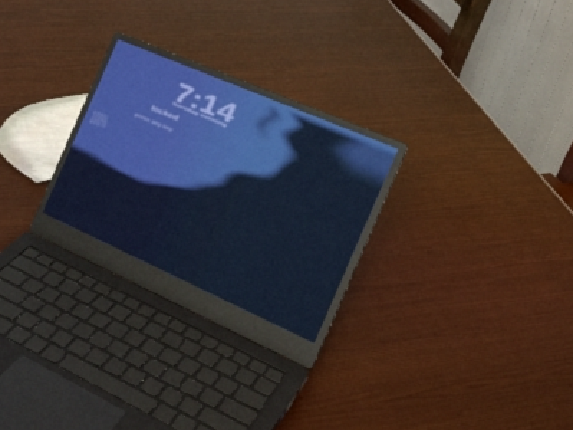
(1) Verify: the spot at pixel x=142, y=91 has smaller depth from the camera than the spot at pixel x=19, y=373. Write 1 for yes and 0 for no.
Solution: 0
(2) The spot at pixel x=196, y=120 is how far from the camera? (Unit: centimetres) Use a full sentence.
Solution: Relative to the camera, the spot at pixel x=196, y=120 sits at a depth of 86.1 centimetres.
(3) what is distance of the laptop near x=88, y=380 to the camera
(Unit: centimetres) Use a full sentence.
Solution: The laptop near x=88, y=380 sits 75.7 centimetres from the camera.
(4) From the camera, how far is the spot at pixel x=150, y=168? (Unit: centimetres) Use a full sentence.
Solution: Along the camera's viewing axis, the spot at pixel x=150, y=168 is 86.7 centimetres out.
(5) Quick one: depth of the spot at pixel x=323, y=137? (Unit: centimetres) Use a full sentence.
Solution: Measured from the camera, the spot at pixel x=323, y=137 is 82.9 centimetres away.
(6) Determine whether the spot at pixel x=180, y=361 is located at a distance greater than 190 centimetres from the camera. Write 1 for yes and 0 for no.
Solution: 0
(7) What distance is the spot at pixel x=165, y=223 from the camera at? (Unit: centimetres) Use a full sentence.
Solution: From where the picture was taken, the spot at pixel x=165, y=223 is about 85.7 centimetres away.
